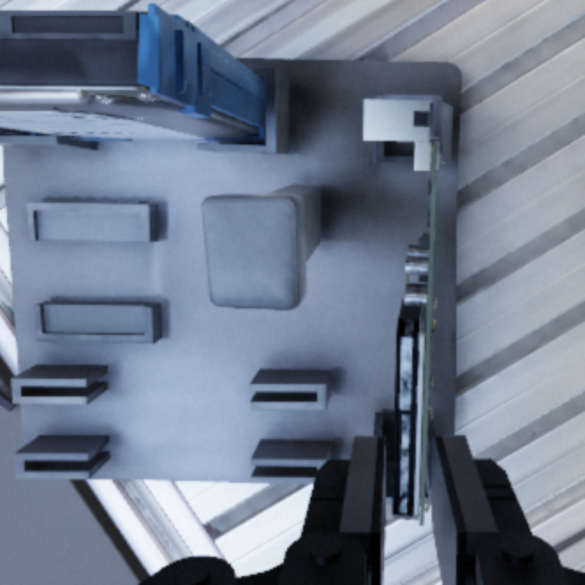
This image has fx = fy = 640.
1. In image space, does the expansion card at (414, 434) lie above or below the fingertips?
above
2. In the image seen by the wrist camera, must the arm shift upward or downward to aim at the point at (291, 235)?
up
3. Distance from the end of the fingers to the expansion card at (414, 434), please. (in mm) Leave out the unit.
109
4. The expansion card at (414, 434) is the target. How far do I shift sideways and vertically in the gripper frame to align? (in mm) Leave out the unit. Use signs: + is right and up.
[6, -37]
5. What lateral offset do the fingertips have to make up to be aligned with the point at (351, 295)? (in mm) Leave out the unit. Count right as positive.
-21
